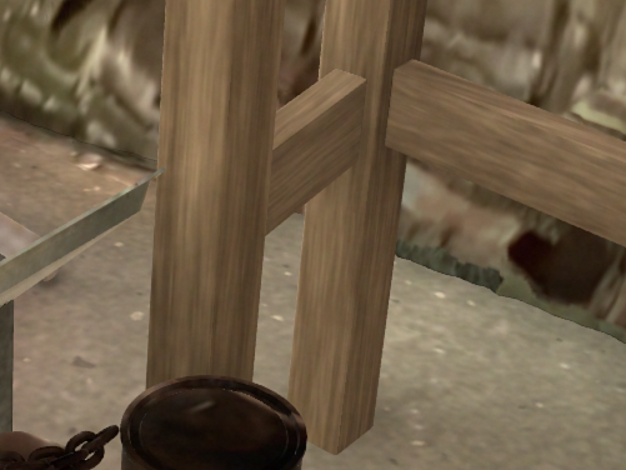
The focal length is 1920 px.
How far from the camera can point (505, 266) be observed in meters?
1.551

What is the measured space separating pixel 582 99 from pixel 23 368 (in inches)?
18.61

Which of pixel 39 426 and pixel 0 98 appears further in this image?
pixel 0 98

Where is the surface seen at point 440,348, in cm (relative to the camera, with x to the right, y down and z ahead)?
(9.8, 8.7, 148.5)

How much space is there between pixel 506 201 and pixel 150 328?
0.493m

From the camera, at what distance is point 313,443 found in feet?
4.483

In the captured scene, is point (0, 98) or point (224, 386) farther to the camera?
point (0, 98)

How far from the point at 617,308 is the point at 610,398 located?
9.4 centimetres

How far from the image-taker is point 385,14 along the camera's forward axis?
118.0 centimetres

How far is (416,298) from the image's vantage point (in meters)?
1.542

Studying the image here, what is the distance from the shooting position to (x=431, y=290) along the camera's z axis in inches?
61.14

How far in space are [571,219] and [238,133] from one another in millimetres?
238

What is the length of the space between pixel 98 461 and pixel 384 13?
0.347m

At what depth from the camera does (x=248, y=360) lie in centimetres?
115.4

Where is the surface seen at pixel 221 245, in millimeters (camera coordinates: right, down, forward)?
(-51, 6, 1079)

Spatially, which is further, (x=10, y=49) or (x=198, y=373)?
(x=10, y=49)

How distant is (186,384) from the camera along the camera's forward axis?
3.483 feet

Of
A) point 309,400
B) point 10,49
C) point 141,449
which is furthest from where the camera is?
point 10,49

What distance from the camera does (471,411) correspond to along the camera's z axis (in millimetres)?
1418

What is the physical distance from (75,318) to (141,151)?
0.855 ft

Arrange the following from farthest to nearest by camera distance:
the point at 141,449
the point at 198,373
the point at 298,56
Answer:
the point at 298,56
the point at 198,373
the point at 141,449

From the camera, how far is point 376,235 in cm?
127.9

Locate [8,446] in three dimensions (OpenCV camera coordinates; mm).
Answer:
(-160, 111, 1012)
